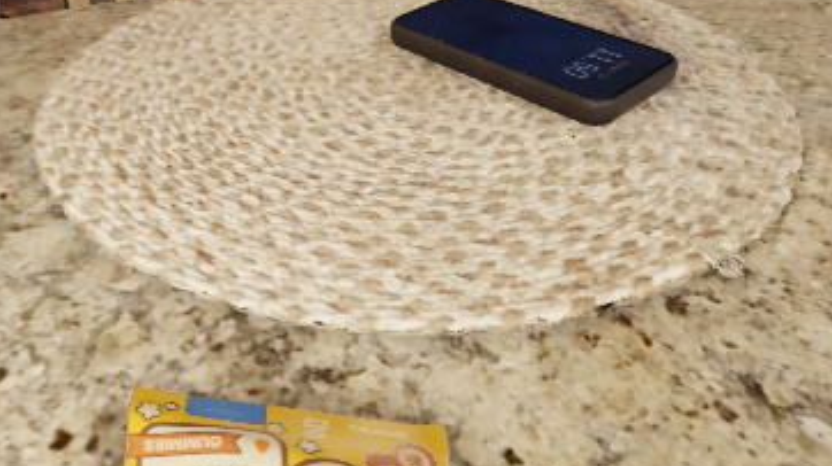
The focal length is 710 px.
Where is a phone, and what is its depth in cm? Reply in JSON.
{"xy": [541, 63], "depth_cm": 36.0}
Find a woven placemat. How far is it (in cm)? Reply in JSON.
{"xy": [327, 214], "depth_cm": 29.1}
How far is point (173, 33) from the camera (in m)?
0.441
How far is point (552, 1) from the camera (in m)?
0.457
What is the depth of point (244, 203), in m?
0.300
